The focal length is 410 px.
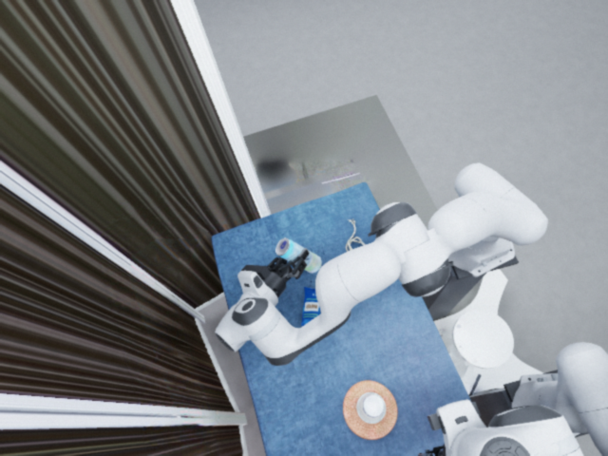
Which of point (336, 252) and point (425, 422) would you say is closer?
point (425, 422)

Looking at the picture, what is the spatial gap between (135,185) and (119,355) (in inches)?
17.54

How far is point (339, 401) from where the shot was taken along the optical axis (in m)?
1.22

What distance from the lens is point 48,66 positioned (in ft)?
2.52

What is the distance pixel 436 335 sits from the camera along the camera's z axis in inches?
50.28

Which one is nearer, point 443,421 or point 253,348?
point 443,421

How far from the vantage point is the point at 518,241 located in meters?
1.02

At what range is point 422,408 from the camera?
3.920 ft

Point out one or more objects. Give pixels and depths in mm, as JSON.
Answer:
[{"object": "orange woven coaster", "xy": [366, 387], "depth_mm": 1228}, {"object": "light blue drink can", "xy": [294, 251], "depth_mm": 1163}]

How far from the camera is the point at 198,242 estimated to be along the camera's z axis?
1539mm

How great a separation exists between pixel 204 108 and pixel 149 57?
20.3 cm

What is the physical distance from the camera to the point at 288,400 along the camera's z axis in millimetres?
1237

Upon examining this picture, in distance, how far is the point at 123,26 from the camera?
77.5 cm

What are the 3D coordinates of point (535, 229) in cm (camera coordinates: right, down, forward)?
(55.5, 0.3, 99.2)

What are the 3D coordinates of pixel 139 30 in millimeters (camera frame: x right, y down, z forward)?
(-319, -381, 799)

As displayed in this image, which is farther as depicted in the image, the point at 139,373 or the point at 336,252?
the point at 336,252

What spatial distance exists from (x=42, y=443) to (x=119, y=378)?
321mm

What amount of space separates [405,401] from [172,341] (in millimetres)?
811
